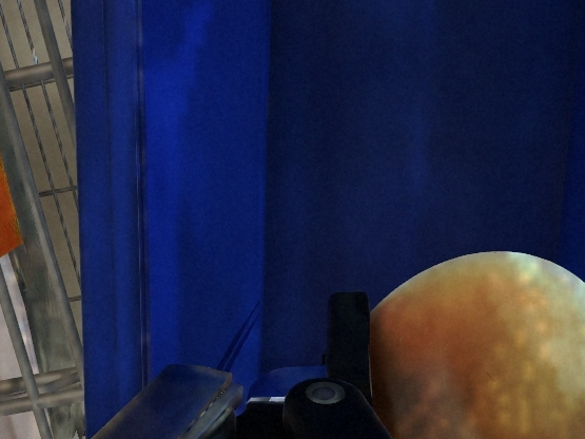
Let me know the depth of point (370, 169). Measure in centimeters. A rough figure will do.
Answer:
28cm.
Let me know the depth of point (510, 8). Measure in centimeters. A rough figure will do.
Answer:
27cm.
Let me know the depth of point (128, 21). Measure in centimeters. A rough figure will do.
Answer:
15cm.
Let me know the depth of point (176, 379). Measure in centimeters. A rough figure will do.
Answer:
12cm.
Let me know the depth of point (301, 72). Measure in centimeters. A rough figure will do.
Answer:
28cm.
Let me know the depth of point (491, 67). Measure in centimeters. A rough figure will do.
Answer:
27cm.
